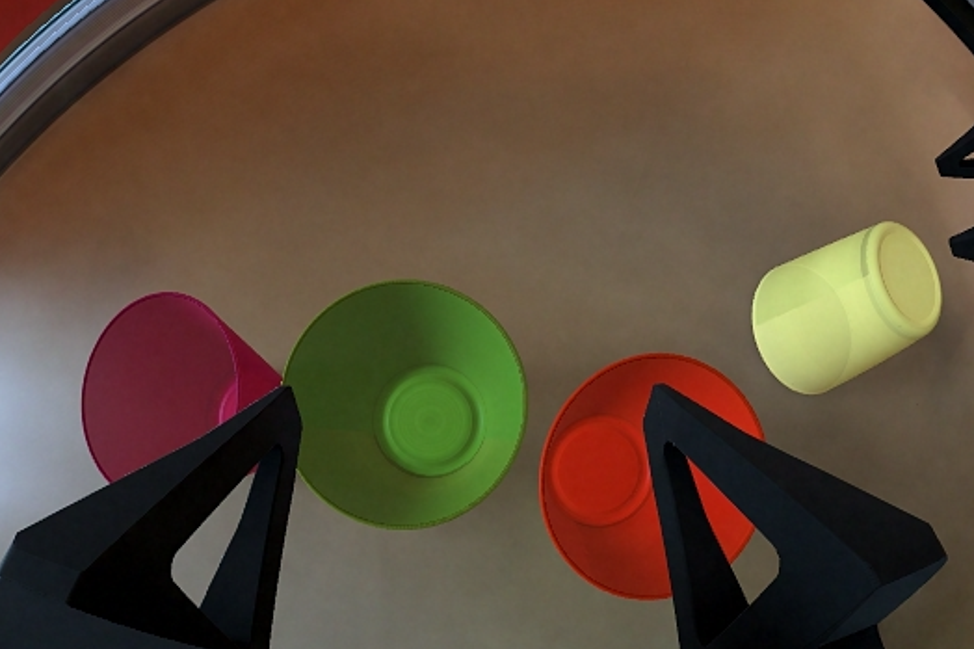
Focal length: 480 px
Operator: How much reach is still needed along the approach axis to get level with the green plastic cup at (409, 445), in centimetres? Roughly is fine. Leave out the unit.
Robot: 7
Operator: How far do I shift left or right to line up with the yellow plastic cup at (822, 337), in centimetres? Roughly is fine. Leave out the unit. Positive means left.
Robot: -16
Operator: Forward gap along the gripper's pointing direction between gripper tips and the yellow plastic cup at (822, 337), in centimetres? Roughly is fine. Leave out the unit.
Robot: 6
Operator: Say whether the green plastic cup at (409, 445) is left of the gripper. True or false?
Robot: true
